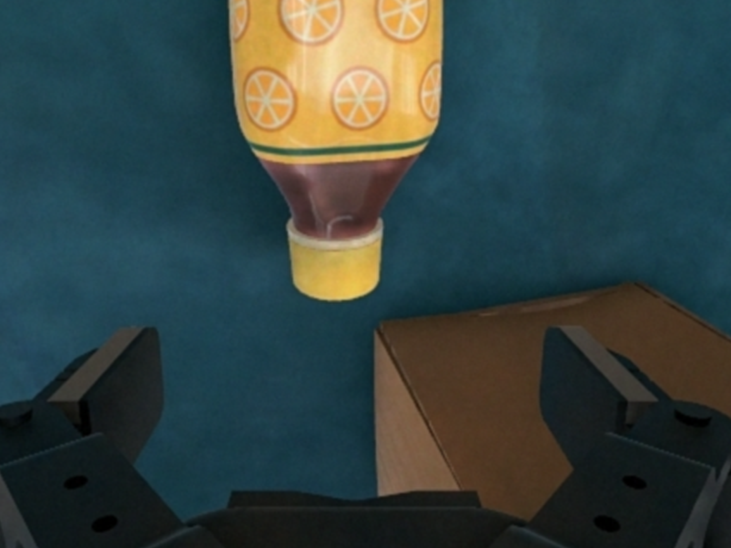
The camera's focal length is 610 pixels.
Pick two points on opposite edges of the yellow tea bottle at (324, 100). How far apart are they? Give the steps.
Actual span ≈ 5.6 cm
Edge pixels: (234, 100), (439, 100)
Span in the image = 439 − 234 = 205 px
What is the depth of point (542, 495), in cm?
16.2
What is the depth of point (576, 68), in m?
0.230
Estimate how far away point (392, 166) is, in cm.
17.4
